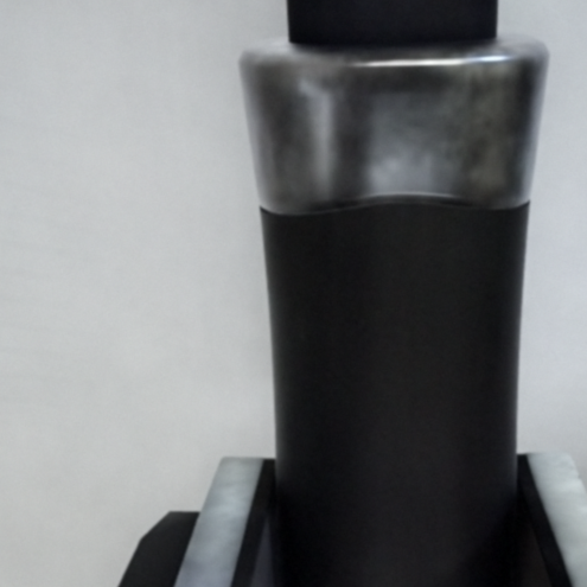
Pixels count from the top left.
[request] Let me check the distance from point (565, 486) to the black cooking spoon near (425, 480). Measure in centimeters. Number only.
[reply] 1.7
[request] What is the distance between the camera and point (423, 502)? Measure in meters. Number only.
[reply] 0.079
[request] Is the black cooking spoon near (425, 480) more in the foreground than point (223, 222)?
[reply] Yes
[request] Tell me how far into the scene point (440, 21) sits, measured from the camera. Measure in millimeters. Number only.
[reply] 68
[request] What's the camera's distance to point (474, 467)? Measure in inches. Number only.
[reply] 3.1
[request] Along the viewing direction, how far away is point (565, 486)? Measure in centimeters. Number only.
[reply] 8.6
